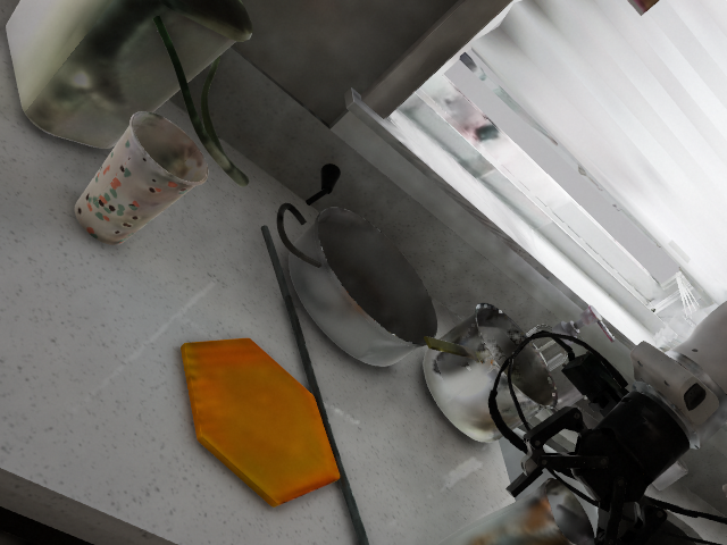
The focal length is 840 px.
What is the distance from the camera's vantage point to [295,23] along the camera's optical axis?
106.5cm

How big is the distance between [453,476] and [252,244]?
37.8 cm

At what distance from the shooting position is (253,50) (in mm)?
1083

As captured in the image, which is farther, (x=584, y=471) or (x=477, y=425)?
(x=477, y=425)

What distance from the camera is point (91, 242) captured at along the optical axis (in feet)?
2.627

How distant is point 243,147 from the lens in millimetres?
1155

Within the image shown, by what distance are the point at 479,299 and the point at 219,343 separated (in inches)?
24.60

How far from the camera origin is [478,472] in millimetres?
1095

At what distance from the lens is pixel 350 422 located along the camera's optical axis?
0.941 metres

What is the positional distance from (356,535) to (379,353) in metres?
0.262

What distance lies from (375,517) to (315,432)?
0.351 ft

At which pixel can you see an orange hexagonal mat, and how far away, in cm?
(273, 457), 79.0 cm

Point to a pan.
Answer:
(385, 294)

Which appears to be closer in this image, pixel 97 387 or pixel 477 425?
pixel 97 387

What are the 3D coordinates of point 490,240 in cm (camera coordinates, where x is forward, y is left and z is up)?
(129.5, -19.5, 5.0)

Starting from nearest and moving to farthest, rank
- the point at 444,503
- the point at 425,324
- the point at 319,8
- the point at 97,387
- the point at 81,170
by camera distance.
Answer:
1. the point at 97,387
2. the point at 81,170
3. the point at 444,503
4. the point at 319,8
5. the point at 425,324

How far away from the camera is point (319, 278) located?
39.55 inches

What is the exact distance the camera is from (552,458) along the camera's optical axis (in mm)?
809

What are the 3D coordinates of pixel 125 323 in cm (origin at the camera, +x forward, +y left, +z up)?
(76.5, 21.7, -4.6)

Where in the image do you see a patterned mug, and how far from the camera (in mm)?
(103, 211), 788 mm
